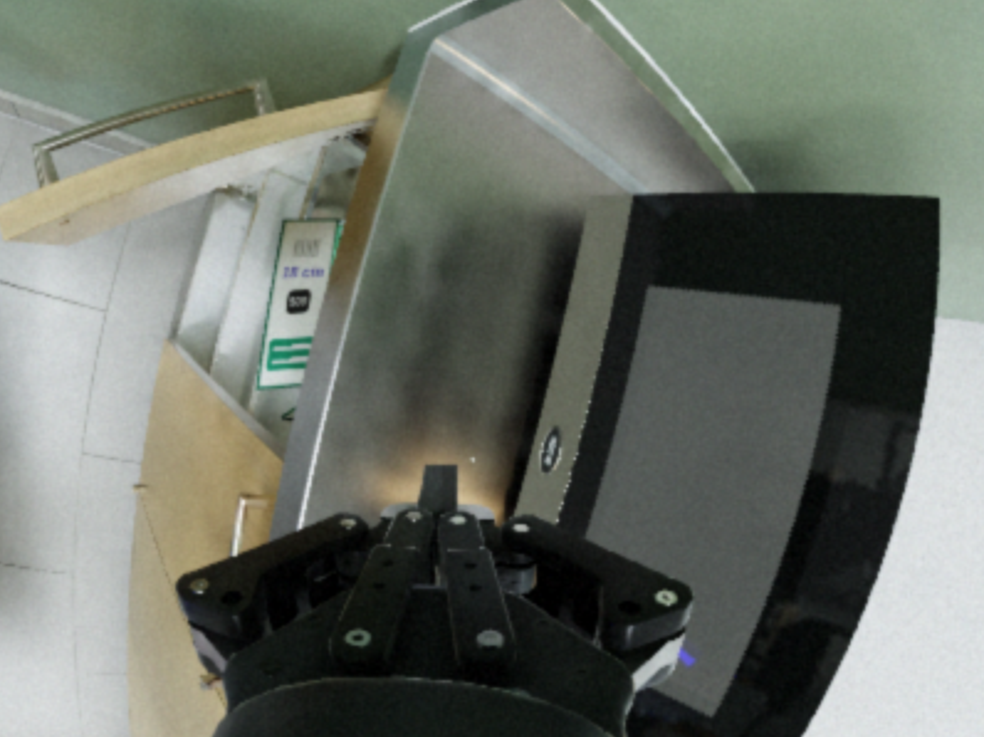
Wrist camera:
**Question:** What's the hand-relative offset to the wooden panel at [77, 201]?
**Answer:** left: 7.8 inches, up: 4.7 inches, forward: 2.1 inches

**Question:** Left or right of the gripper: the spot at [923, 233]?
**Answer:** right

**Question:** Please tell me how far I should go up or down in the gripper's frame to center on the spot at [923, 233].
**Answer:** up: 4.1 inches

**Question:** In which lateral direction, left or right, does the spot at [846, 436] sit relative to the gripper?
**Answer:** right

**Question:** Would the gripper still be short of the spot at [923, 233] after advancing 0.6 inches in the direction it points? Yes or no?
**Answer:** yes

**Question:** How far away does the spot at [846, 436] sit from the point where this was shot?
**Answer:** 8.8 inches

